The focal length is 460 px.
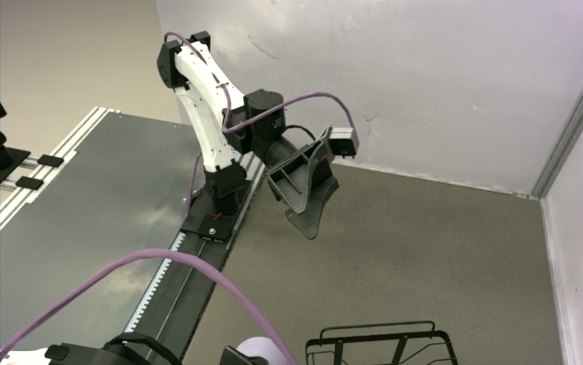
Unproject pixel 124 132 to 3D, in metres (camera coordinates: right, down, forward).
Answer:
(-0.499, -0.150, 1.376)

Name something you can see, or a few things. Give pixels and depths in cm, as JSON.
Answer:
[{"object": "black dish rack", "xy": [321, 341], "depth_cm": 65.2}]

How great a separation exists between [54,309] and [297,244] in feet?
2.506

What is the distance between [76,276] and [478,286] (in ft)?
2.895

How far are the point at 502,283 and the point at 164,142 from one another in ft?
3.137

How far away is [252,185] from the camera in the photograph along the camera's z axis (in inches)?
48.32

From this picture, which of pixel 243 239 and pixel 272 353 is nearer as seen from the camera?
pixel 272 353

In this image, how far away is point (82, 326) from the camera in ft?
3.064

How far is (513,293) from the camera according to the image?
3.253ft

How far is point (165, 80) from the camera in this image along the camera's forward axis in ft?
3.160

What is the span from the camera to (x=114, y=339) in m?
0.376

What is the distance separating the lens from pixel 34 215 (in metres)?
1.144

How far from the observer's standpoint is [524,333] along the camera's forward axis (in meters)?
0.928

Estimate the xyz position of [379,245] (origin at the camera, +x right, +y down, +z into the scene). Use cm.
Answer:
(20.7, 14.8, 108.4)

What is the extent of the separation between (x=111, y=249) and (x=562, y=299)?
1010mm

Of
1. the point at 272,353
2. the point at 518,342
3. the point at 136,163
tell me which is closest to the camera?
the point at 272,353

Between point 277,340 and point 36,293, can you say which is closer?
point 277,340

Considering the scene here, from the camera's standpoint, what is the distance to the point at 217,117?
2.765 feet
